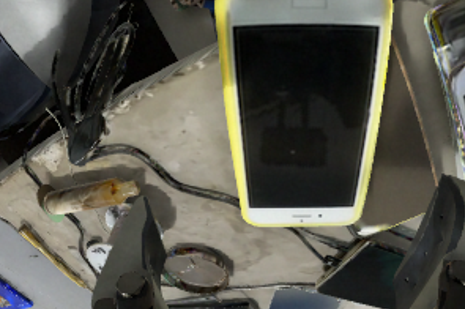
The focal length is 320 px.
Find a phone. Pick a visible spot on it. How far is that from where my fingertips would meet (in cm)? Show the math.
Where the fingertips would meet: pixel (286, 193), depth ≈ 12.7 cm
Phone: pixel (271, 55), depth ≈ 13.3 cm
Forward = object depth - fingertip depth = 13.3 - 12.7 = 0.6 cm
Right of the fingertips ≈ -0.6 cm
Down from the fingertips ≈ -5.8 cm
Distance = √(forward² + right² + down²) = √(0.6² + (-0.6)² + (-5.8)²) = 5.9 cm
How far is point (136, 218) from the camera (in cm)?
9.9
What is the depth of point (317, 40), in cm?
12.8
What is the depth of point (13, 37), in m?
0.328
